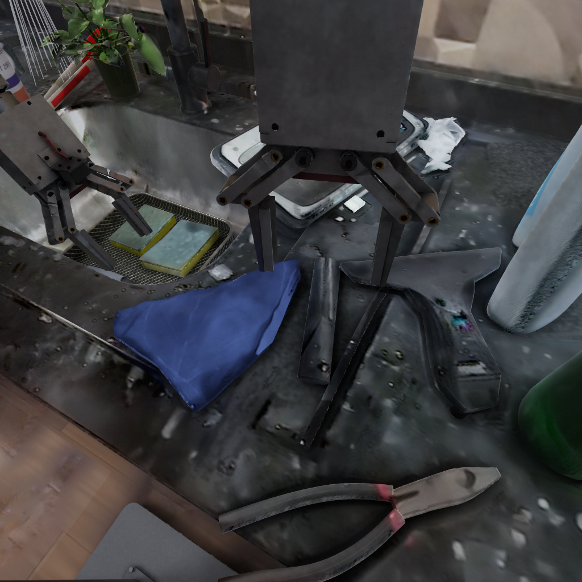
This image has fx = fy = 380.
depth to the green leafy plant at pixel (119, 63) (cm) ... 61.7
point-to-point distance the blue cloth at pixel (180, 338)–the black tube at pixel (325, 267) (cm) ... 15.7
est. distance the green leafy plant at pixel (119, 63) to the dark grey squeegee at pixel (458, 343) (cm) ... 65.2
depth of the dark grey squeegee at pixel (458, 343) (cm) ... 33.2
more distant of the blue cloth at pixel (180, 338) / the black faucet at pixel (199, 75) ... black faucet
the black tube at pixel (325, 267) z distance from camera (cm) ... 39.1
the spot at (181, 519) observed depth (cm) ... 108.9
